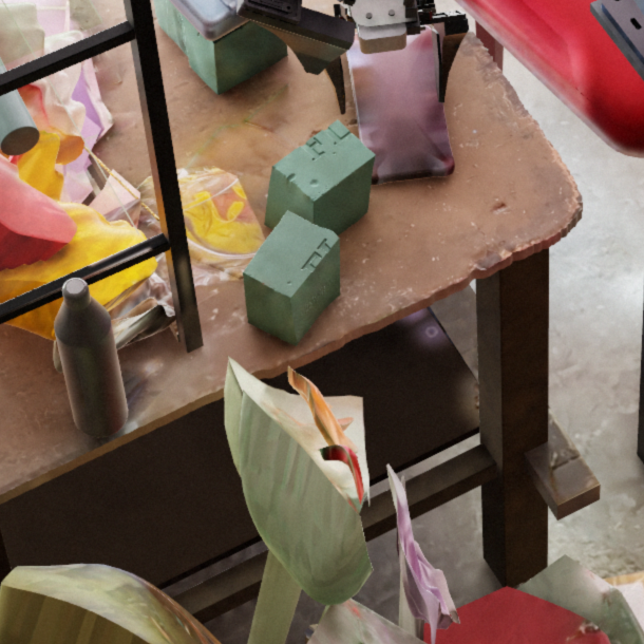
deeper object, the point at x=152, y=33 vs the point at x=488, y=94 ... The point at x=488, y=94.
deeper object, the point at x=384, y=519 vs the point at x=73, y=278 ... The point at x=384, y=519.
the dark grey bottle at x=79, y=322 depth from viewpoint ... 9.0 ft.
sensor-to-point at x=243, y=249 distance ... 9.8 ft.
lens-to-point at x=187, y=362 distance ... 9.6 ft.
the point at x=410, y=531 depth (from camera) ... 9.2 ft.
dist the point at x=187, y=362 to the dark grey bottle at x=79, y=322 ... 0.7 ft.
